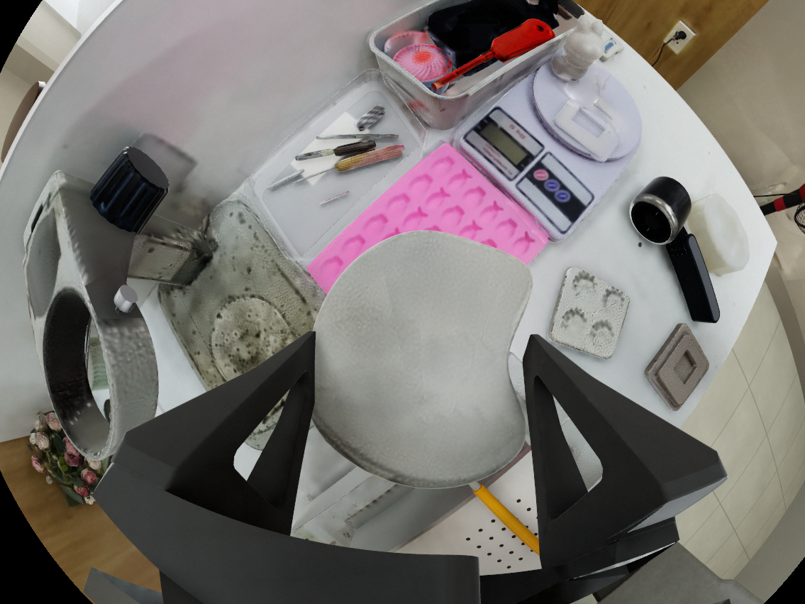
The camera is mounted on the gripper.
Taking depth into account, the grey microscope stand at (x=237, y=279) and the grey kidney-shaped slab at (x=423, y=360) are 0.258 m apart.
The camera's distance to the grey kidney-shaped slab at (x=423, y=360) comes out to 0.107 m.
From the lens, the light grey square mold at (x=585, y=328) is about 0.288 m away.
Measured from the camera, the grey microscope stand at (x=237, y=279) is 0.284 m away.
To grasp the grey kidney-shaped slab at (x=423, y=360), the gripper must open about 0.068 m.
